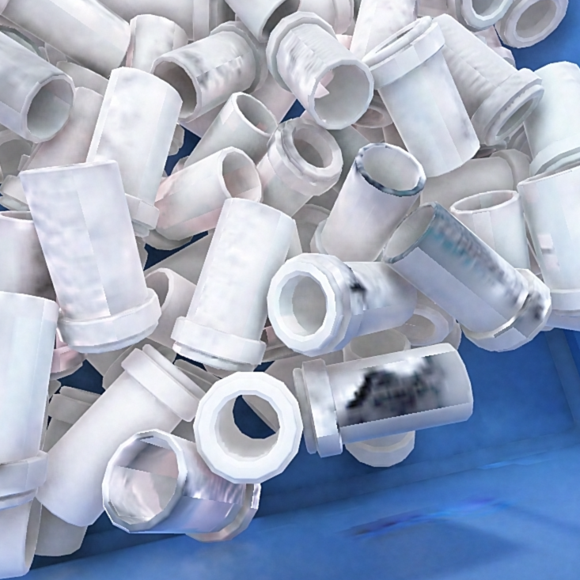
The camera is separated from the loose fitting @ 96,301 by 12 centimeters.
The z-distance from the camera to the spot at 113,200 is 12 centimeters.
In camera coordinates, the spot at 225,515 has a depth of 13 centimeters.
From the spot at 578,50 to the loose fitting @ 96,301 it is 23 centimeters.
